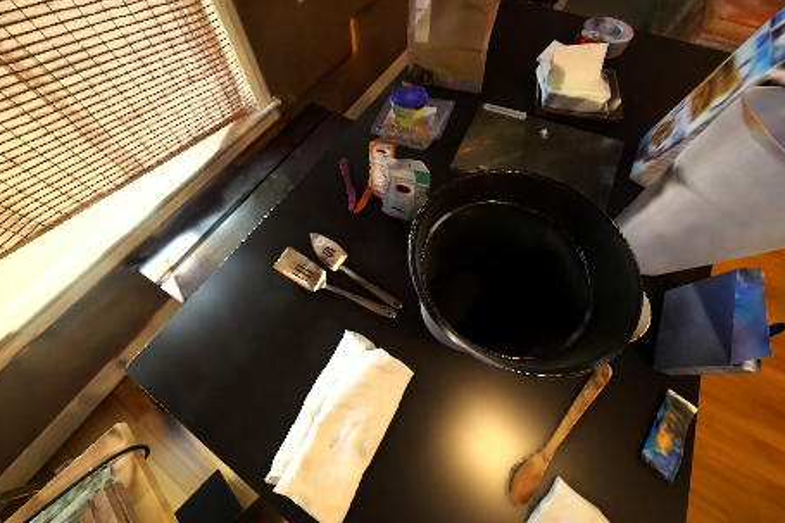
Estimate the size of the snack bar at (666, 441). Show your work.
Actual size ≈ 13.3 cm
Edges: (655, 470), (684, 400)
Size in the image = √((684 - 655)² + (470 - 400)²) = 76 px
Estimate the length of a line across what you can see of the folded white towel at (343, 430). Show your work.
Actual size ≈ 14.2 cm
Edges: (301, 409), (377, 447)
Size in the image = √((377 - 301)² + (447 - 409)²) = 85 px
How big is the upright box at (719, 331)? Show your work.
Actual size ≈ 17.7 cm
Edges: (718, 274), (721, 374)
Size in the image = √((721 - 718)² + (374 - 274)²) = 100 px
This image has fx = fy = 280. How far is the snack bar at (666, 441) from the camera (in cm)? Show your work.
Distance = focal length × actual size / size in the image = 280 × 13.3 / 76 = 49.0 cm
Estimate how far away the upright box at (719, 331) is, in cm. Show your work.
Distance = focal length × actual size / size in the image = 280 × 17.7 / 100 = 49.6 cm
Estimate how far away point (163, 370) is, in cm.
54.2
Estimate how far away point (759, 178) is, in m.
0.35
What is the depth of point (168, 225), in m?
1.09
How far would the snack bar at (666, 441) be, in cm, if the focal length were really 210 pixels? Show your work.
Distance = focal length × actual size / size in the image = 210 × 13.3 / 76 = 36.8 cm
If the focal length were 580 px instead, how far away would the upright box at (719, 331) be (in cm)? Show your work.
Distance = focal length × actual size / size in the image = 580 × 17.7 / 100 = 102.7 cm
